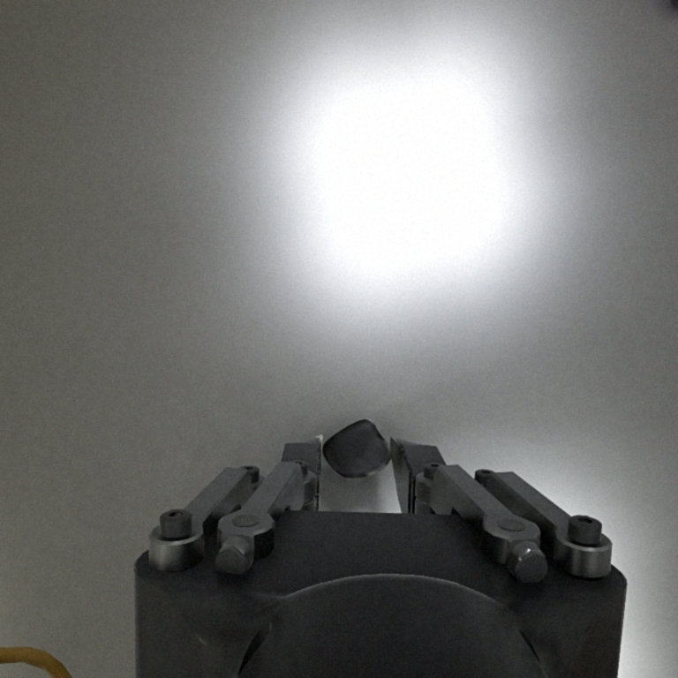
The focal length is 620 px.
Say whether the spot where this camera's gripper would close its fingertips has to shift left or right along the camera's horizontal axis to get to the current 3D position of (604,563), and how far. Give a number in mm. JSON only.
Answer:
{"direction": "right", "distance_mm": 42}

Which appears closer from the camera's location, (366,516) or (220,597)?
(220,597)

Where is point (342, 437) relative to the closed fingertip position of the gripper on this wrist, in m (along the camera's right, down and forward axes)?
(-0.005, -0.003, -0.008)

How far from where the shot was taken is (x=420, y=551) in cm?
12.3

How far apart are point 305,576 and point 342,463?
111mm

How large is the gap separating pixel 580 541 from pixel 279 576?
2.20 inches

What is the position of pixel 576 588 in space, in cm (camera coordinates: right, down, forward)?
(4.3, 4.5, 11.2)

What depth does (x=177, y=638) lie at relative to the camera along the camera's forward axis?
105mm

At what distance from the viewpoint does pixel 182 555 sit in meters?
0.112

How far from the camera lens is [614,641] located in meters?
0.113

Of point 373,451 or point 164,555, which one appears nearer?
point 164,555

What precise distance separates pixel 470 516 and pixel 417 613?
0.056 m

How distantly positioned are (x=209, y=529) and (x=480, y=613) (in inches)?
2.40

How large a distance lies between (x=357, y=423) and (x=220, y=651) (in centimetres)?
13.0

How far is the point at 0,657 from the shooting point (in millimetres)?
56

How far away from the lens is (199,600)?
0.105 metres

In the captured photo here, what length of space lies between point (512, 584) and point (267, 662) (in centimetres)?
5.1

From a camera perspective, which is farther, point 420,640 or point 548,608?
point 548,608

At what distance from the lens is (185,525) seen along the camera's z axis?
0.114 metres

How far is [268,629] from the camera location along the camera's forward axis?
0.092 meters

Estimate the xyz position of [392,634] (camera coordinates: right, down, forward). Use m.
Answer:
(0.007, 0.036, 0.076)

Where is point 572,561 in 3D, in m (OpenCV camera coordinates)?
(0.043, 0.041, 0.113)

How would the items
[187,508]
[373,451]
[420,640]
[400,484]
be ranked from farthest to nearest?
[373,451] → [400,484] → [187,508] → [420,640]

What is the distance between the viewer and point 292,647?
0.080 m

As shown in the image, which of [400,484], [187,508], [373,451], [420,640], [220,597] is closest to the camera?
[420,640]

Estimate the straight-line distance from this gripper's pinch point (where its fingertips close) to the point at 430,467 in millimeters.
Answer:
71
